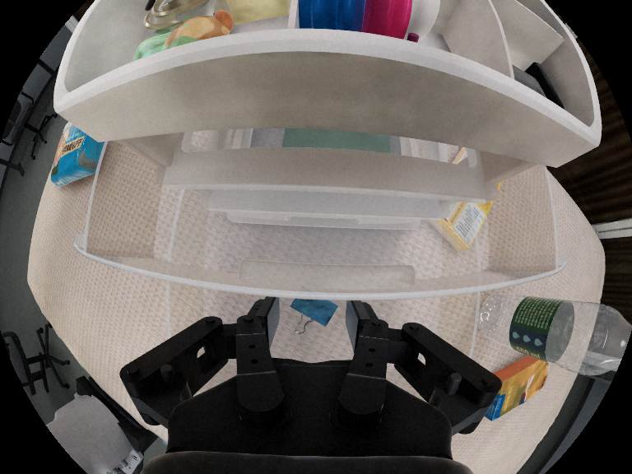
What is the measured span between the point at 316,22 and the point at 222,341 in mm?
124

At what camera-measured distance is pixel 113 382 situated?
21.0cm

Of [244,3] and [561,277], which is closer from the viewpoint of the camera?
[244,3]

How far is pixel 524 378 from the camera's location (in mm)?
186

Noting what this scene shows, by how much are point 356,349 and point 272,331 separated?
0.065 m

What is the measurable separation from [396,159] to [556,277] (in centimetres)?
41.8

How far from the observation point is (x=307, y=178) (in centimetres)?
10.8

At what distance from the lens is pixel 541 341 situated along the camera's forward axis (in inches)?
4.45

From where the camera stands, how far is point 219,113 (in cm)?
4.9

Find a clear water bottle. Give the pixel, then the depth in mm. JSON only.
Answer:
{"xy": [519, 315], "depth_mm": 153}

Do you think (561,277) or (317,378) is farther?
(561,277)

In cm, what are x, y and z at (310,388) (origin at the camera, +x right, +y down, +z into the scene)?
(-0.2, 4.8, 6.1)

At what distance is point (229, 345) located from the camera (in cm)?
9.5

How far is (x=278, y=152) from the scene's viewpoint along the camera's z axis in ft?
0.359

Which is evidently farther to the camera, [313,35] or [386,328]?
[386,328]

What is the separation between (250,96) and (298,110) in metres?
0.012

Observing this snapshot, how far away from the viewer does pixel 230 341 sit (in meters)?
0.095

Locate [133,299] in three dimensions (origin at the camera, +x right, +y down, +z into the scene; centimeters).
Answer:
(-24.4, 8.3, 22.8)
